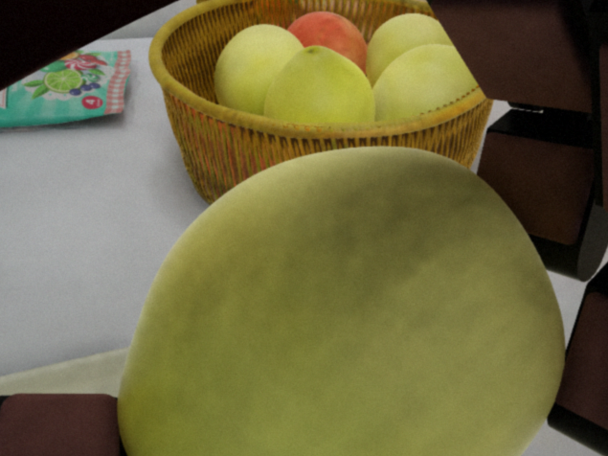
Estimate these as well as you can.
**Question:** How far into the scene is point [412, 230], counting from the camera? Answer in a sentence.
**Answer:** That's 93 mm.

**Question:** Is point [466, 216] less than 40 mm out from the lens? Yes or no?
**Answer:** no

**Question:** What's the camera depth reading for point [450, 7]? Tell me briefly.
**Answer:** Depth: 104 mm.

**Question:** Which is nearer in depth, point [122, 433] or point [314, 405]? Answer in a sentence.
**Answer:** The nearer one is point [314, 405].

